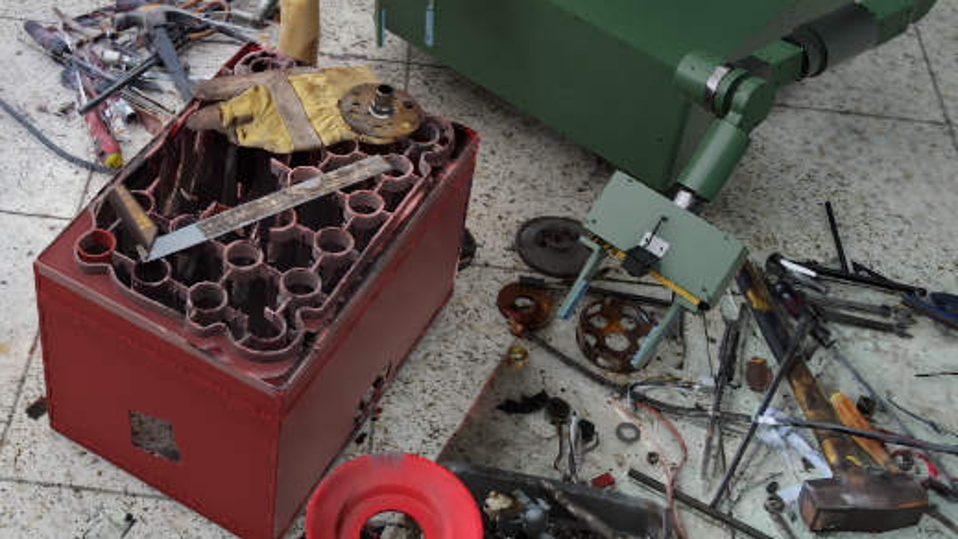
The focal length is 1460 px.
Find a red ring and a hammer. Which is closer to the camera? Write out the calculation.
Red ring: at (390, 480), depth ≈ 137.7 cm
Hammer: at (838, 504), depth ≈ 156.3 cm
Compare the depths: 137.7 < 156.3
Closer to the camera: red ring
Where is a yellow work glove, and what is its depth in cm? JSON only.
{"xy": [292, 100], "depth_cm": 160.8}
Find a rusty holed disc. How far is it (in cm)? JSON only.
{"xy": [610, 311], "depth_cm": 180.7}
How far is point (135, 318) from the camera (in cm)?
139.9
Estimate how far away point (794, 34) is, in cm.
158.4
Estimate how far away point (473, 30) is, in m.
1.999
